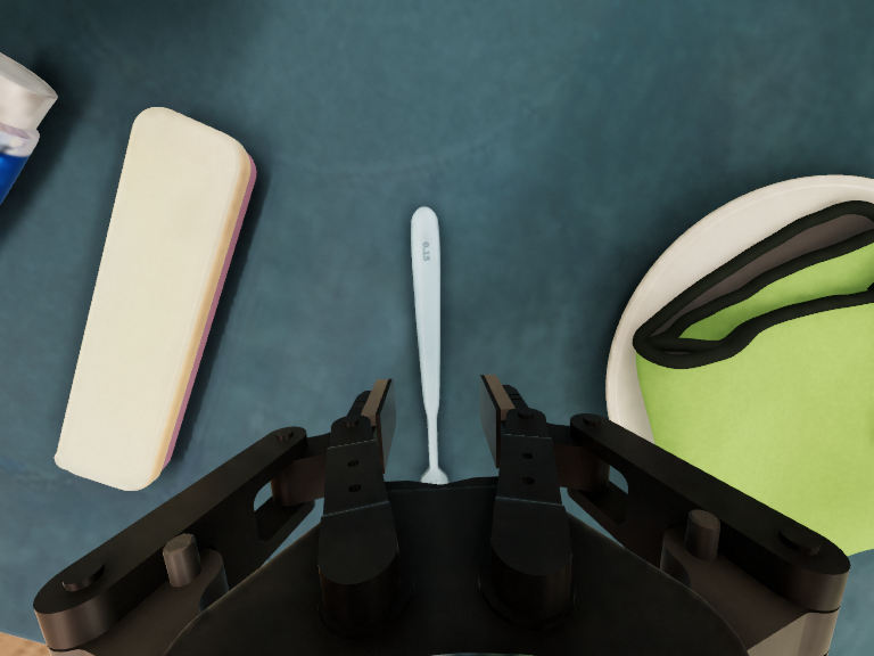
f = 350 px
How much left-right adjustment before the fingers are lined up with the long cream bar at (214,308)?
Left 12.1 cm
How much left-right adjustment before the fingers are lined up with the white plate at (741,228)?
Right 15.7 cm
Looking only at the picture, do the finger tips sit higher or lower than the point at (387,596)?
Higher
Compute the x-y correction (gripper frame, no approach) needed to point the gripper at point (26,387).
Left 23.8 cm, then down 1.5 cm
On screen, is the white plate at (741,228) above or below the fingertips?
Above
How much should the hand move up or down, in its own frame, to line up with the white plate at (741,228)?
Up 7.4 cm
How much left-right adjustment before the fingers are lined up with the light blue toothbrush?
Left 0.5 cm
